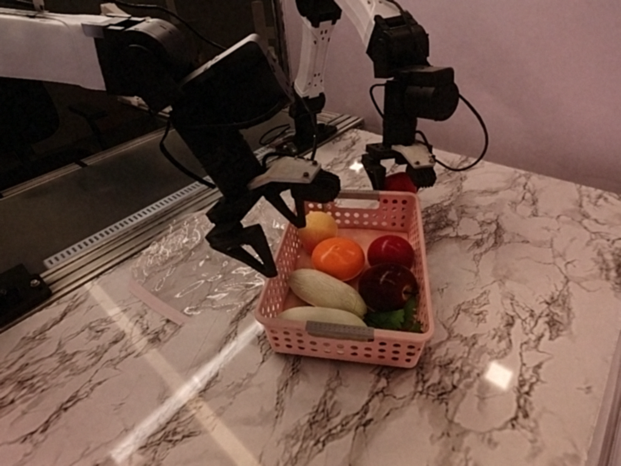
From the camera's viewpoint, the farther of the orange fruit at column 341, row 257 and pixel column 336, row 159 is pixel column 336, row 159.
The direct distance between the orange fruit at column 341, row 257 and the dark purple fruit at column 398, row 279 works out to 9.9 cm.
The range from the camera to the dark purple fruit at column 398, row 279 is 46.5 cm.
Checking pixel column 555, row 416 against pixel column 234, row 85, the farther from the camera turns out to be pixel column 555, row 416.
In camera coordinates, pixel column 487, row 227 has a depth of 64.9 cm.
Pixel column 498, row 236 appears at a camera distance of 62.7 cm.
